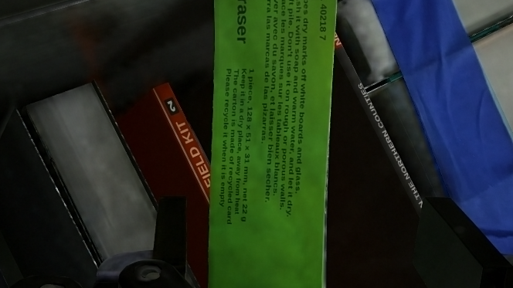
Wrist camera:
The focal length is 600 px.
(1) Relative to the gripper, how far over to the left or right is the green box located at (267, 99), in cm?
Solution: Left: 0.9 cm.
(2) Report the depth value at the green box located at (267, 99). [cm]
Solution: 17.3 cm.
(3) Gripper-frame vertical error to the green box located at (267, 99), in cm?
Solution: Up: 3.2 cm.
(4) What is the lateral distance, with direction, from the gripper tips to point (106, 76), in cm?
Solution: Left: 6.5 cm.
(5) Distance of point (74, 27) from the gripper fingertips, in cm?
Solution: 8.3 cm.
(6) Is the closest approach of the TCP's axis to point (344, 39) within 4.1 cm?
Solution: No.
(7) How far should the fingers shift up or down, in the wrist frame, to be in line with point (106, 76), in cm?
Solution: Up: 2.4 cm.
